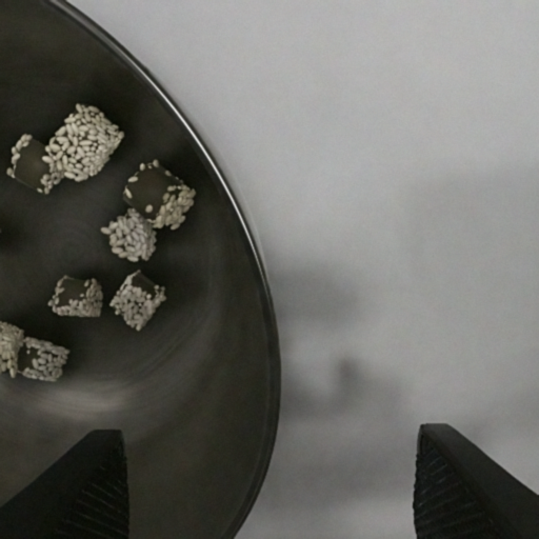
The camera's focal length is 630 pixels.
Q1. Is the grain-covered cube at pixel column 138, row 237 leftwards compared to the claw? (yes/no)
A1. yes

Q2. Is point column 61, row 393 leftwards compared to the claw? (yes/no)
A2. yes

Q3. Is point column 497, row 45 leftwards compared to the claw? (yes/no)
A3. no

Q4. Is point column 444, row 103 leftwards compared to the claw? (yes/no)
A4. no

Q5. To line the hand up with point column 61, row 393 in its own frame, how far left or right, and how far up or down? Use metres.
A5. Go 0.093m to the left and 0.073m down.

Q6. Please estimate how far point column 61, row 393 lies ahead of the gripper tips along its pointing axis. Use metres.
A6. Estimated 0.152m.

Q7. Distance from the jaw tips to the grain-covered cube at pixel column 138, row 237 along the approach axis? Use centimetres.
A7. I'd say 13.0cm.

